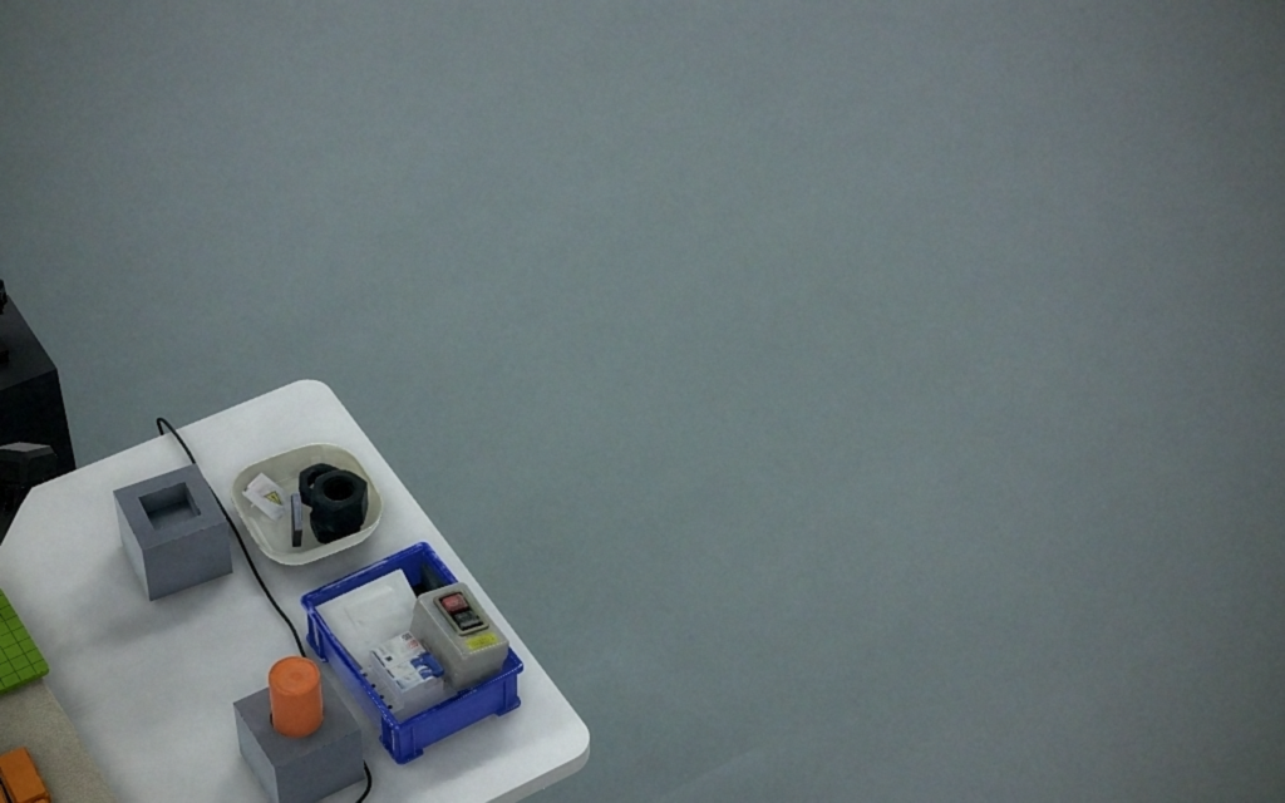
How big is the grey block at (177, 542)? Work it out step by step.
Actual size ~ 11.9 cm
Endpoints: (154, 477), (193, 586)
Apparent size = sqrt((193 - 154)**2 + (586 - 477)**2) = 116 px
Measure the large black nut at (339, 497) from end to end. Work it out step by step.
Actual size ~ 6.5 cm
Endpoints: (338, 470), (341, 531)
Apparent size = sqrt((341 - 338)**2 + (531 - 470)**2) = 61 px
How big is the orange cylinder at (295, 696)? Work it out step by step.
Actual size ~ 7.7 cm
Endpoints: (291, 656), (299, 736)
Apparent size = sqrt((299 - 291)**2 + (736 - 656)**2) = 80 px
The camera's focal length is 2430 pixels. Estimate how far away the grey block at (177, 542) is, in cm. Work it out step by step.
Depth = focal length * actual size / apparent size = 2430 * 11.9 / 116 = 249.3 cm
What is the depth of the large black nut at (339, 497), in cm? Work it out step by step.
Depth = focal length * actual size / apparent size = 2430 * 6.5 / 61 = 258.9 cm
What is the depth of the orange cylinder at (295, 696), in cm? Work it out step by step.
Depth = focal length * actual size / apparent size = 2430 * 7.7 / 80 = 233.9 cm
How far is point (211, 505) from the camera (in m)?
2.474
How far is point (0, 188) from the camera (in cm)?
406.1
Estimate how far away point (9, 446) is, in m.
2.279
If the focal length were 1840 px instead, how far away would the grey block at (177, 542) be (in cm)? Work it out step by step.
Depth = focal length * actual size / apparent size = 1840 * 11.9 / 116 = 188.8 cm
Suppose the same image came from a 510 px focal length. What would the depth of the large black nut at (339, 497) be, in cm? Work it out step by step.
Depth = focal length * actual size / apparent size = 510 * 6.5 / 61 = 54.3 cm
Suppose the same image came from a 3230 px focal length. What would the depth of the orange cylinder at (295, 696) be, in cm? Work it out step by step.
Depth = focal length * actual size / apparent size = 3230 * 7.7 / 80 = 310.9 cm
